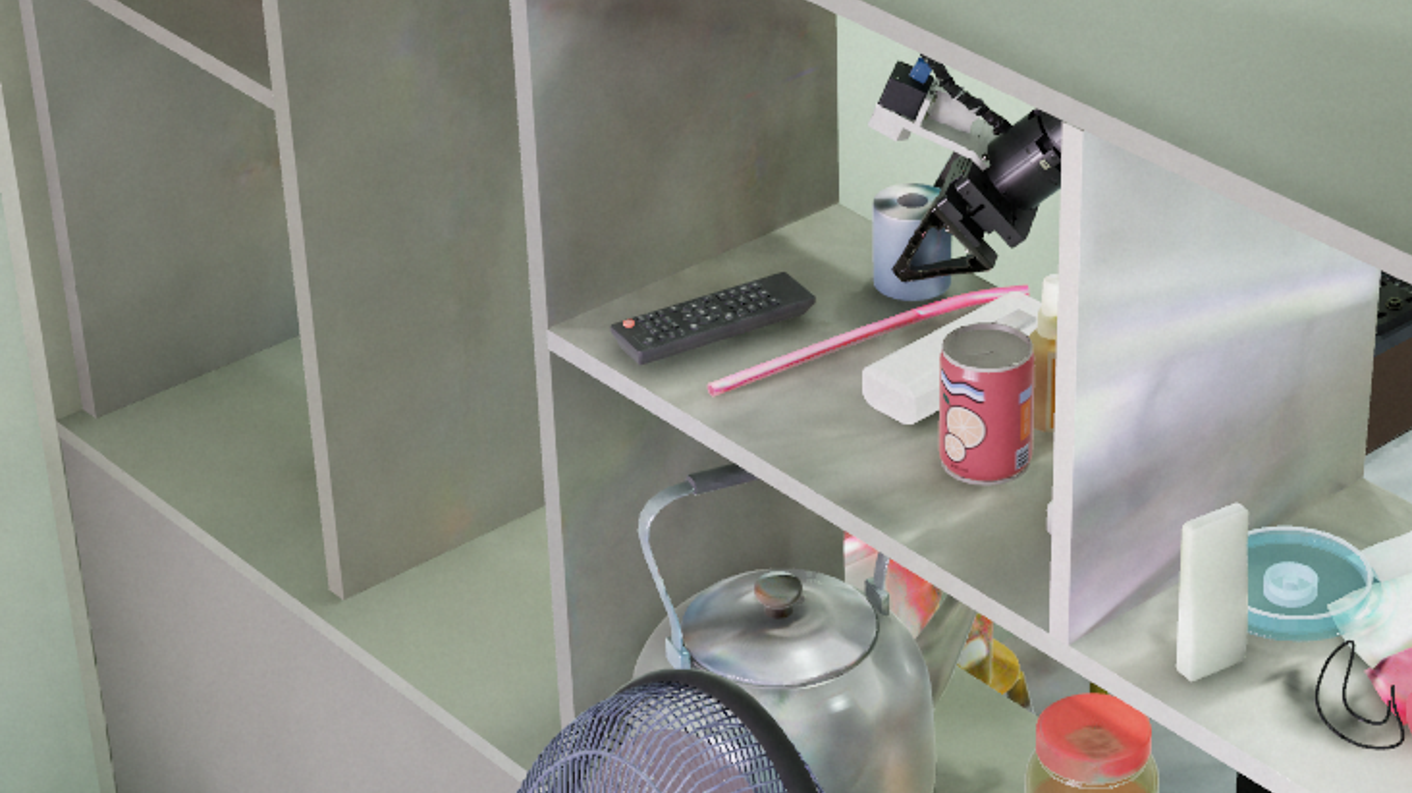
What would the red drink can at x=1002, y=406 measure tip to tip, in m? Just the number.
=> 0.11
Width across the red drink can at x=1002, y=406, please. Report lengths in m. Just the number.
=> 0.06
